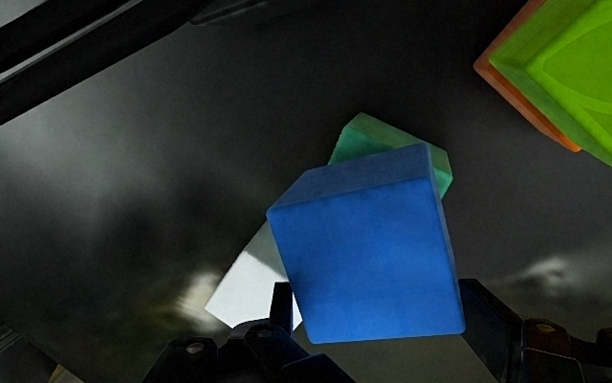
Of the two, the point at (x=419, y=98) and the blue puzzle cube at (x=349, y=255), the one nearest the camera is the blue puzzle cube at (x=349, y=255).
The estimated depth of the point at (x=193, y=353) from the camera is 104 millimeters.
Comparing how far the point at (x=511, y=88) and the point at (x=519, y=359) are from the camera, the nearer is the point at (x=519, y=359).
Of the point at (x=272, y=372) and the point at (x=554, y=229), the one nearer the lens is the point at (x=272, y=372).
